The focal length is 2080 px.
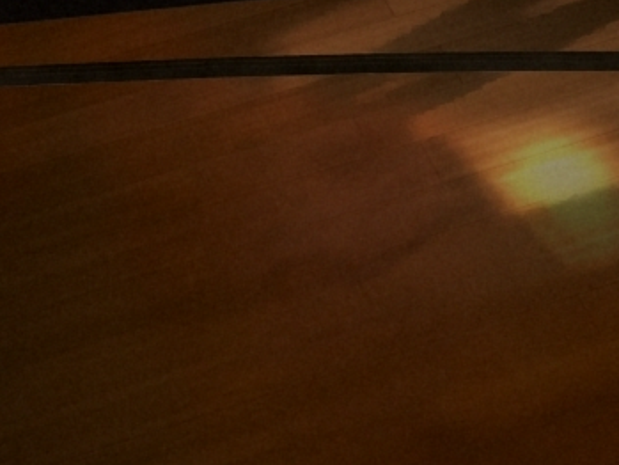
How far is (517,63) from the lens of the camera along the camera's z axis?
1.263 ft

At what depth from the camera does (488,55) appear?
1.263ft

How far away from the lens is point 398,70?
38.5 centimetres

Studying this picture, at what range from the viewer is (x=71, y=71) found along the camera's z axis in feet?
1.239

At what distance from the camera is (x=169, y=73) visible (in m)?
0.380

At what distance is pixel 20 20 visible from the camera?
35.9 centimetres
